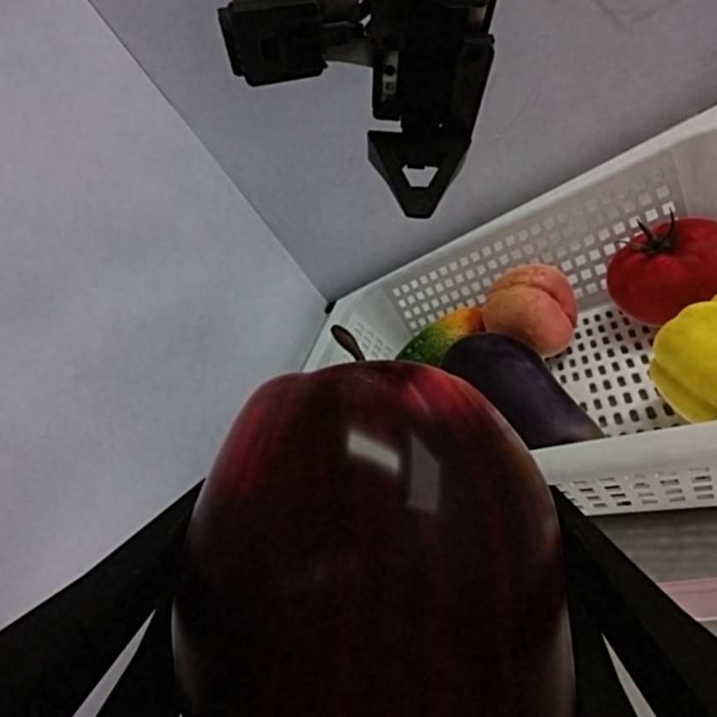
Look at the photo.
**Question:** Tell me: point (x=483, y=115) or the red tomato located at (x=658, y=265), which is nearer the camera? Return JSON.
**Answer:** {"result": "red tomato located at (x=658, y=265)"}

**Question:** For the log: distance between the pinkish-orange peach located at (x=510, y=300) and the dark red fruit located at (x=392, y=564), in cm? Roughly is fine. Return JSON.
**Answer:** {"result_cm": 28}

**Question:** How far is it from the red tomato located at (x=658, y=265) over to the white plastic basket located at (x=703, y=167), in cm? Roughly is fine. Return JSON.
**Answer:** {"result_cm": 9}

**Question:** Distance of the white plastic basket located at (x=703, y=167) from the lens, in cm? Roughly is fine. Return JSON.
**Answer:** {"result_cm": 25}

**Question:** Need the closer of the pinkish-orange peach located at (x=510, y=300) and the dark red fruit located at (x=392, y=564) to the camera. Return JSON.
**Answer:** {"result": "dark red fruit"}

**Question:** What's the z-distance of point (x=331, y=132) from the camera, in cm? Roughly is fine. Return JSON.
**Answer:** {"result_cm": 63}

